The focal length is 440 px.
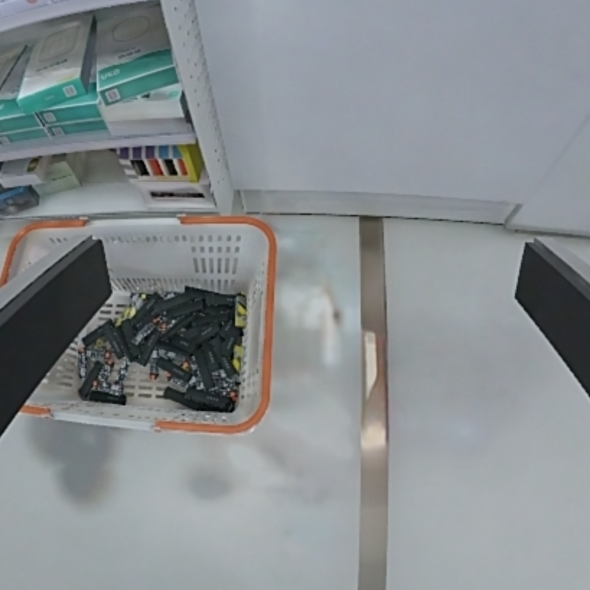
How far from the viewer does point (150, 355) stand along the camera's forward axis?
0.832 m

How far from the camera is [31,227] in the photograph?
69.0 centimetres

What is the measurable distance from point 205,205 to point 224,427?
36.7cm

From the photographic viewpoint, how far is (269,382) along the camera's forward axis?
588 millimetres

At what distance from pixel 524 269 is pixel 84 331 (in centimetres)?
92.5

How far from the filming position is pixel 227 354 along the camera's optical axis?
2.616 feet

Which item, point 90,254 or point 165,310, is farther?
point 165,310

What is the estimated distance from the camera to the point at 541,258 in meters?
0.068

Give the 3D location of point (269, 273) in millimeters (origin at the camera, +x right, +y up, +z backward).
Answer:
(-39, 32, -647)

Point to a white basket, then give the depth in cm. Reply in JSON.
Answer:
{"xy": [256, 269], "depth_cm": 76.4}

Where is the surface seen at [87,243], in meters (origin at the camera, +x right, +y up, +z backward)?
(-0.040, 0.010, -0.077)

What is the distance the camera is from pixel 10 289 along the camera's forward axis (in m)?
0.059

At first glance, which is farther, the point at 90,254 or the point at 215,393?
the point at 215,393

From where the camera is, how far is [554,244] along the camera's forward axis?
72 mm

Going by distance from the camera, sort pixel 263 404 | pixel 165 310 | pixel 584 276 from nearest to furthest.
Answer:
pixel 584 276 < pixel 263 404 < pixel 165 310

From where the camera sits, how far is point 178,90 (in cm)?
47.4

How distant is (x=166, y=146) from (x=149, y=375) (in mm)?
459

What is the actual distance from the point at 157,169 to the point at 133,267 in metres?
0.238
